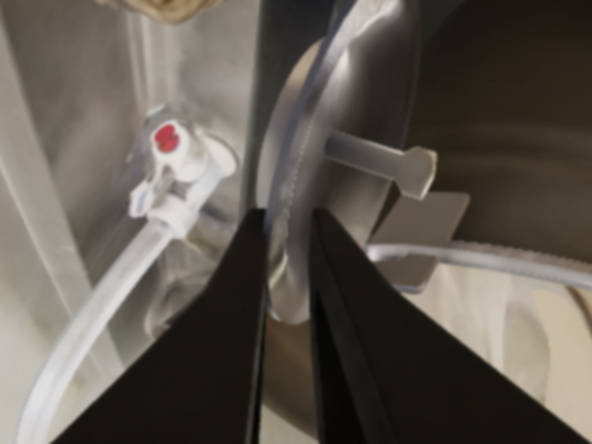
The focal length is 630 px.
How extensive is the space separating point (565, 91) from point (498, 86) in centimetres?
3.0

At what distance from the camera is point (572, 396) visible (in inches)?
8.79

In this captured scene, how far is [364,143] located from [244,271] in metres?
0.051

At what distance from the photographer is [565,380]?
0.226 meters

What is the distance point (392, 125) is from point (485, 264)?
4.8 cm

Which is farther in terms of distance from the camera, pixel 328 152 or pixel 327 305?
pixel 328 152

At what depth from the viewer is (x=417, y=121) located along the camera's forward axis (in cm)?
26.4

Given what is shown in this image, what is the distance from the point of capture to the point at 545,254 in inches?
6.83

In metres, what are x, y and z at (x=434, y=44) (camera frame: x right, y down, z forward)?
(0.081, -0.100, 0.343)

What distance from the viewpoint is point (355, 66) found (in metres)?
0.130

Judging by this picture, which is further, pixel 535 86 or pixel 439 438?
pixel 535 86

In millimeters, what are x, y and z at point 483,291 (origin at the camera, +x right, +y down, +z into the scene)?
(80, 31, 259)

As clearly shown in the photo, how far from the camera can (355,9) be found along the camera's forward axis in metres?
0.099

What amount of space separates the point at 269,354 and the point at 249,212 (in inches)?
11.70

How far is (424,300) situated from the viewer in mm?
281

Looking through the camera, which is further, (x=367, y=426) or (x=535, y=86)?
(x=535, y=86)

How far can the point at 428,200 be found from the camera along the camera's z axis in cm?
20.2
